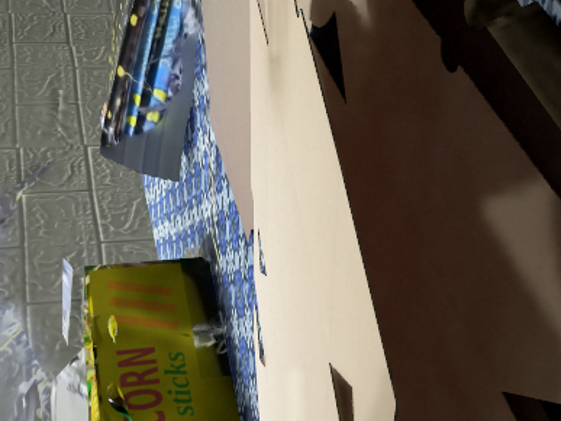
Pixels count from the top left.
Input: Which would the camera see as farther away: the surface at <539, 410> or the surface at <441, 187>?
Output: The surface at <441, 187>.
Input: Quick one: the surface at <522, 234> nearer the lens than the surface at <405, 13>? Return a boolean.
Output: True
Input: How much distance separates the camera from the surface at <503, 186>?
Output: 11.8 inches.
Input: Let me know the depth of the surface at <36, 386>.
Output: 40.9 inches.
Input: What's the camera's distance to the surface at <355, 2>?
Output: 16.7 inches.
